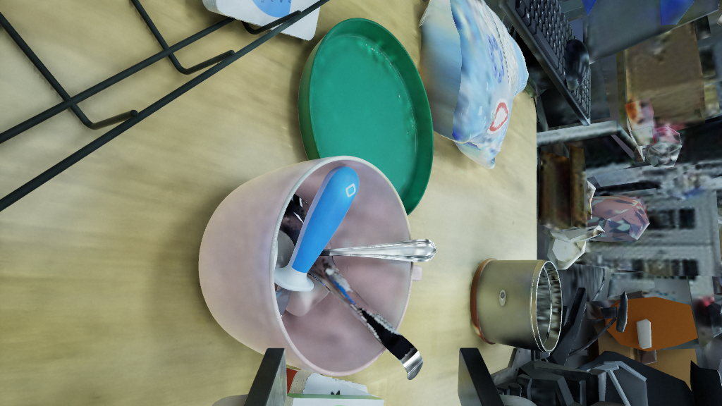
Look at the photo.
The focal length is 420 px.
The steel spoon @ (417, 251) vs the silver pot @ (530, 309): is the first one farther from the camera?
No
Please give distance of the silver pot @ (530, 309) from point (240, 310). (Unit: centimeters) No need to be exact.
40 centimetres or so.
What's the depth to the blue handled utensil @ (333, 202), in centimeters? No need to be exact.
Approximately 25 centimetres.
